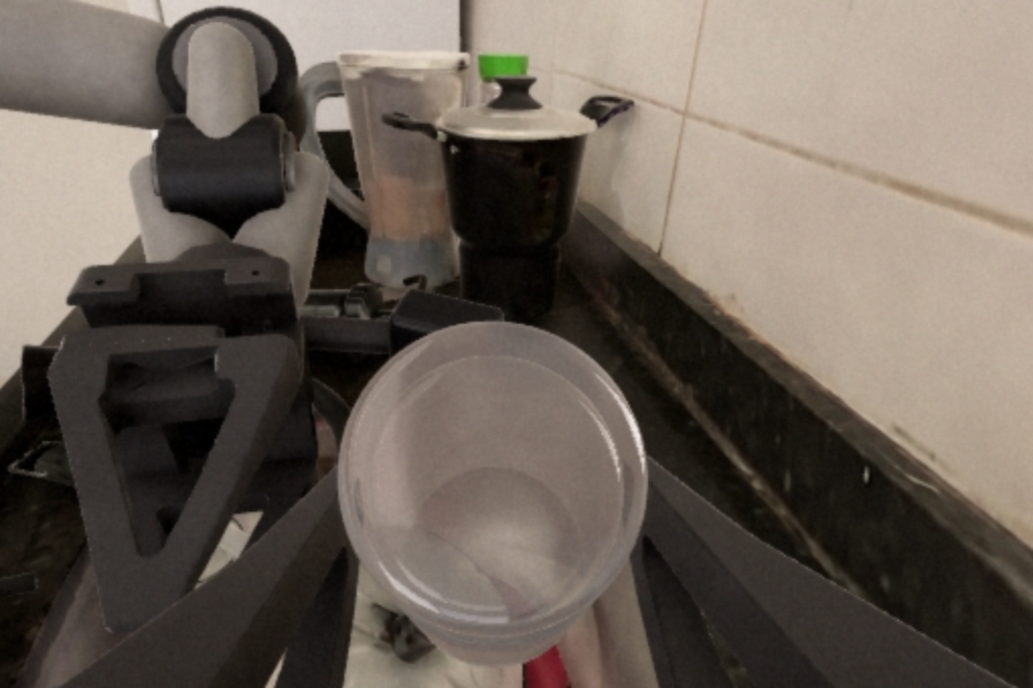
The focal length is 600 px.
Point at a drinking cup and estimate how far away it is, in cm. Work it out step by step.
Position in the image: (477, 488)
Edges: (380, 369), (603, 591)
Size in the image = sqrt((603 - 380)^2 + (591 - 369)^2) = 315 px
True size: about 4.6 cm
Distance = focal length * true size / size in the image = 600 * 4.6 / 315 = 8.8 cm
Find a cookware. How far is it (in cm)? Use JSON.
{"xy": [513, 104], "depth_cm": 53.3}
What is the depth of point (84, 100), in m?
0.28
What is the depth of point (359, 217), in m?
0.66
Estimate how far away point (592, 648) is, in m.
0.43
